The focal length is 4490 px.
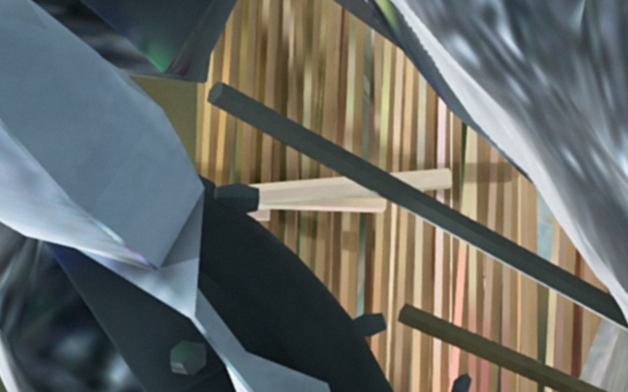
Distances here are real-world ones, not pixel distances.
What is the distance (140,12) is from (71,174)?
69mm

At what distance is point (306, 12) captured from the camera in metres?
0.693

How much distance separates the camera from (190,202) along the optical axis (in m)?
0.472

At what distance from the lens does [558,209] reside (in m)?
0.444

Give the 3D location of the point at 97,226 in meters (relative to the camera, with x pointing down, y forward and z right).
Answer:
(0.003, 0.457, -0.022)

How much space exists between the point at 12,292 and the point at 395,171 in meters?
0.173

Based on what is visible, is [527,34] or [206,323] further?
[206,323]

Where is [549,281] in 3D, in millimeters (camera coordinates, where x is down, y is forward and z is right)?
(9, 490, 26)

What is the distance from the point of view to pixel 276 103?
70.1 centimetres

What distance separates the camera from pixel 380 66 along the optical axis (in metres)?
0.683

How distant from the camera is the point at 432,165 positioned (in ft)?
2.222

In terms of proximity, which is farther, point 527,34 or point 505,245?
point 505,245

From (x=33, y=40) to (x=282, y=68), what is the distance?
247 millimetres

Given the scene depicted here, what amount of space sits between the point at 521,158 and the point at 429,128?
22.1cm

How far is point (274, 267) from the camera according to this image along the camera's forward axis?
52.3 centimetres

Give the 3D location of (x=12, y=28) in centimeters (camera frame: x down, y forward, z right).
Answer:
(-1.7, 44.8, -3.0)

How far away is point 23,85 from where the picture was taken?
17.61 inches

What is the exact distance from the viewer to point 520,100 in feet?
1.391

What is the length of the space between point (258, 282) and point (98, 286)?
21 mm

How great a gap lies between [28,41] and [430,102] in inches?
9.12
